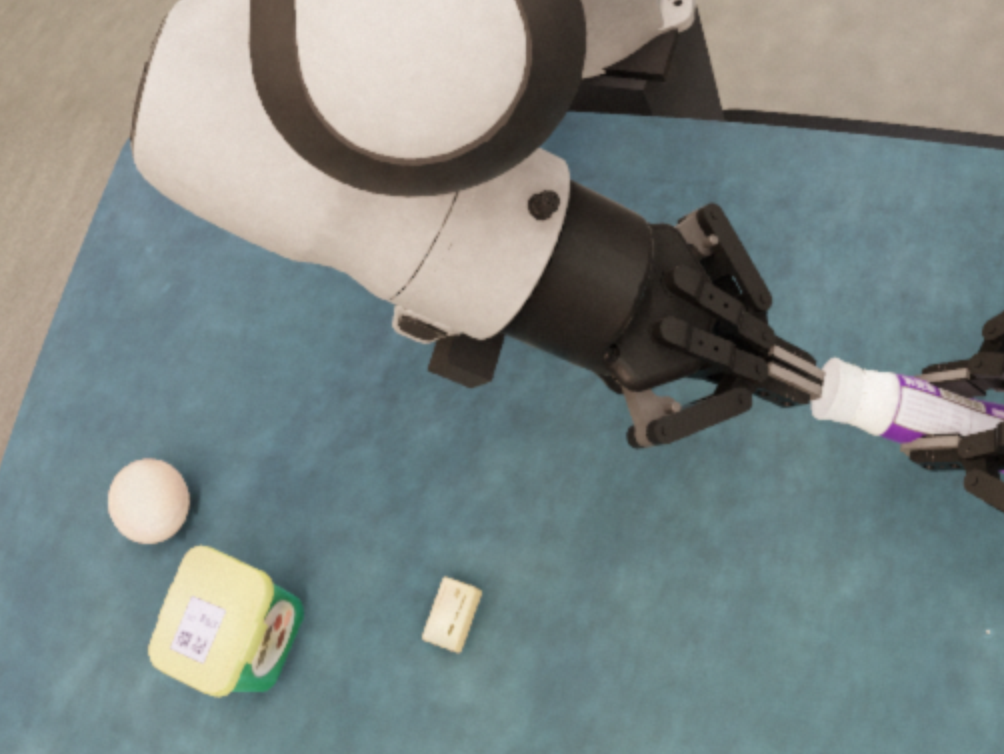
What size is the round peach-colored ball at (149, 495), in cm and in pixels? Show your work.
Actual size ≈ 6.1 cm
Opposite edges: (149, 460), (149, 544)
Size in the image = 544 - 460 = 84 px
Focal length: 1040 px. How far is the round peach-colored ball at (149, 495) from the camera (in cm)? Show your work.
Depth = focal length · actual size / size in the image = 1040 · 6.1 / 84 = 75.5 cm
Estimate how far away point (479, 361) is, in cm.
49.6
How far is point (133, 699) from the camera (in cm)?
70.7
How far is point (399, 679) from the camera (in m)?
0.656
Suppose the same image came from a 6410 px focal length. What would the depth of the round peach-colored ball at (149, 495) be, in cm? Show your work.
Depth = focal length · actual size / size in the image = 6410 · 6.1 / 84 = 465.5 cm
